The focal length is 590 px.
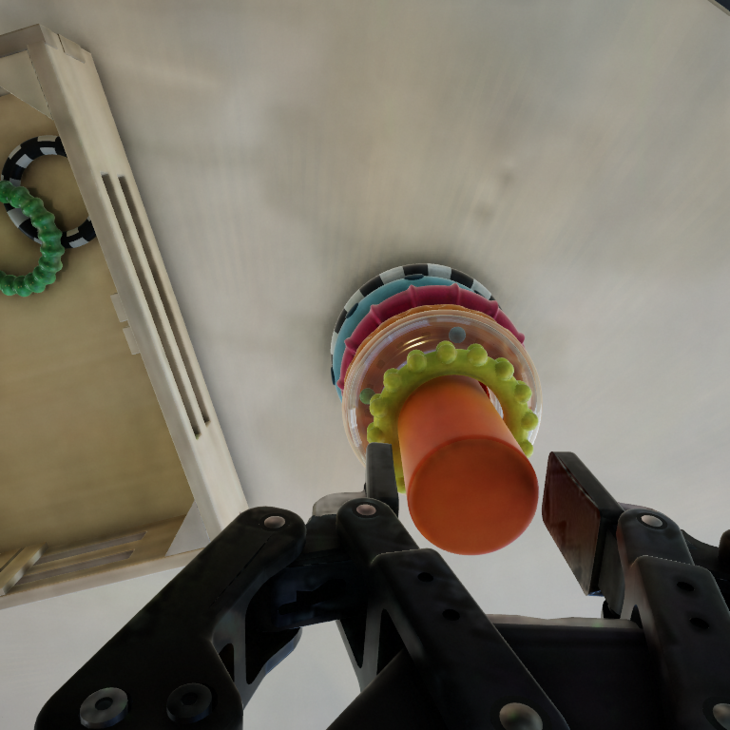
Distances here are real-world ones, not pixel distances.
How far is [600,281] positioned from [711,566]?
258mm

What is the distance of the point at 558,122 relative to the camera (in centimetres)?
32.8

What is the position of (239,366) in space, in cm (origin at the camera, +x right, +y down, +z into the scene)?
(-7.7, 0.1, 36.5)

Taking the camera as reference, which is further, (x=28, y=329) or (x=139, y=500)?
(x=139, y=500)

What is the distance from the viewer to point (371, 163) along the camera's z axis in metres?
0.334

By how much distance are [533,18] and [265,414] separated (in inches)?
10.62

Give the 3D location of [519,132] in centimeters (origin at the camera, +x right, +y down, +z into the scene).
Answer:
(8.6, -12.9, 33.0)

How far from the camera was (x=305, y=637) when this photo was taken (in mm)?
415

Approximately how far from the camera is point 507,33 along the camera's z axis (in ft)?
1.041

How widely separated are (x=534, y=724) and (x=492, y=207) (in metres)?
0.308

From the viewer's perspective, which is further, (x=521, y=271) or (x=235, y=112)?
(x=521, y=271)

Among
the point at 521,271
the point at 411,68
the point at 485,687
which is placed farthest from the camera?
the point at 521,271

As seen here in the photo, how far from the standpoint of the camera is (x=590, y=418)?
37.3 cm

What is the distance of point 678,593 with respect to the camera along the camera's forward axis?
0.092 m

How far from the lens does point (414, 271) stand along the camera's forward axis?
327mm

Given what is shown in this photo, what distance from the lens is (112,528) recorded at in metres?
0.388

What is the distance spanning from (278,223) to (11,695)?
0.389 m

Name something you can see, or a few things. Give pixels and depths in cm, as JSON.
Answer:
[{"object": "checkered ring", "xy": [53, 145], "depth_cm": 32.0}, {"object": "orange rod", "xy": [457, 448], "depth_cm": 17.1}, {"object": "green ring", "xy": [49, 262], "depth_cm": 32.9}]
